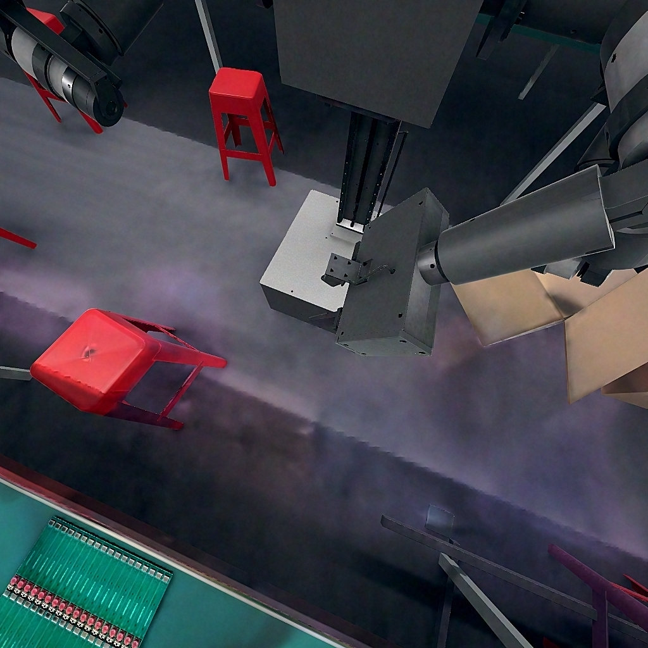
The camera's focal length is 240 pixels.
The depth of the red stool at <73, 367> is 71cm.
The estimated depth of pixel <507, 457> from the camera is 112cm.
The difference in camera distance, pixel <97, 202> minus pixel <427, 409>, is 32cm.
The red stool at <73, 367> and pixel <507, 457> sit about 174cm from each other.
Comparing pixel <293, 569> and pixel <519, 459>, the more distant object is pixel <519, 459>.
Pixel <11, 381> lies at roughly 113cm from the camera.
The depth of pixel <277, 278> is 101cm.
